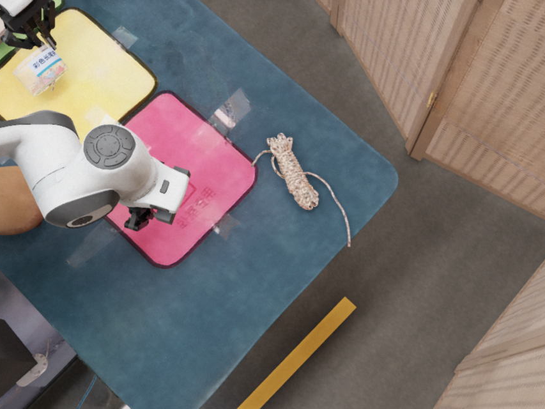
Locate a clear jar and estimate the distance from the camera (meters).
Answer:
(33, 78), 1.447 meters

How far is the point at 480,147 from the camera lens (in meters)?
1.989

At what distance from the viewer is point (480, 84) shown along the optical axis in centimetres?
169.4

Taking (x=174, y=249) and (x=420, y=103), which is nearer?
(x=174, y=249)

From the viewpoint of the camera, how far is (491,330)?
208.4 centimetres

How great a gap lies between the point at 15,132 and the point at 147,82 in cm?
55.1

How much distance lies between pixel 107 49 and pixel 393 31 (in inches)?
30.39

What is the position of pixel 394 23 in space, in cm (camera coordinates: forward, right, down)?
(189.9, 31.4, -46.7)

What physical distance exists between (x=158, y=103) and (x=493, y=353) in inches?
38.58

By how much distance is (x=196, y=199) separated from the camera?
148.0 centimetres

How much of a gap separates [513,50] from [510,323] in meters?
0.737

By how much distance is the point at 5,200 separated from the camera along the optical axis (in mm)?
1382

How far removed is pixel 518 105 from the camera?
5.549 feet

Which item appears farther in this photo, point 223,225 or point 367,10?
point 367,10

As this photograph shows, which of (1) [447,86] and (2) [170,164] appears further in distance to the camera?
(1) [447,86]

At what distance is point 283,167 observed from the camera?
4.789ft

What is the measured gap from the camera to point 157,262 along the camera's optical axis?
1450 mm

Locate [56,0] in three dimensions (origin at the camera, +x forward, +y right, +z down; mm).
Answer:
(1605, -475, -447)
